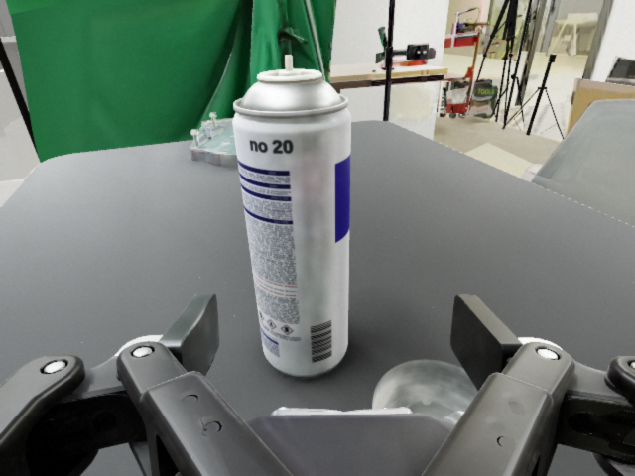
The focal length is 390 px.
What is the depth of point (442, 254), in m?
0.378
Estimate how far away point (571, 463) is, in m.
0.200
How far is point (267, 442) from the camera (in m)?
0.070
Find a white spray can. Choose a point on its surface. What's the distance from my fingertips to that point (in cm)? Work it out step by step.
Where the fingertips would meet: pixel (331, 301), depth ≈ 15.4 cm
White spray can: pixel (301, 169), depth ≈ 18.0 cm
Forward = object depth − fingertip depth = 18.0 − 15.4 = 2.6 cm
Right of the fingertips ≈ -1.3 cm
Down from the fingertips ≈ -5.7 cm
Distance = √(forward² + right² + down²) = √(2.6² + (-1.3)² + (-5.7)²) = 6.4 cm
